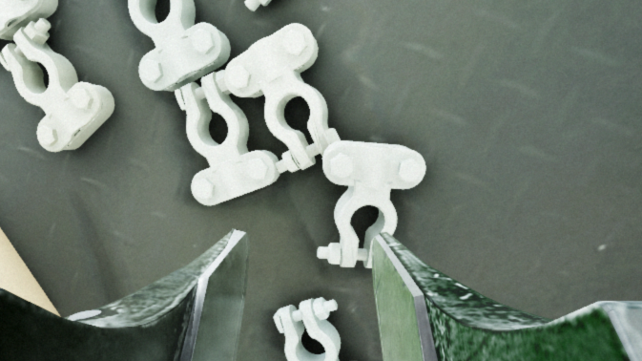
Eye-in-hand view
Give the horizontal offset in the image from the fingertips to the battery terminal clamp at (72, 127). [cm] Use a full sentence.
I need to move sideways to line up with the battery terminal clamp at (72, 127), and the move is 12.6 centimeters left.

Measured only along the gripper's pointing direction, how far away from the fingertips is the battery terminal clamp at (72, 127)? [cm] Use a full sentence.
The forward offset of the battery terminal clamp at (72, 127) from the gripper's fingertips along the approach axis is 9.1 centimeters.

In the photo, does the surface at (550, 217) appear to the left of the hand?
No

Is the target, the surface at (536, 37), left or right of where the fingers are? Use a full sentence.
For alignment with the surface at (536, 37), the direction of travel is right.

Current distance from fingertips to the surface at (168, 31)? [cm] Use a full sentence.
Distance from the claw tips to the surface at (168, 31) is estimated at 13.2 centimeters.

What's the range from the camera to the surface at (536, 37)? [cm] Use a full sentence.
The range from the camera to the surface at (536, 37) is 18.7 centimeters.

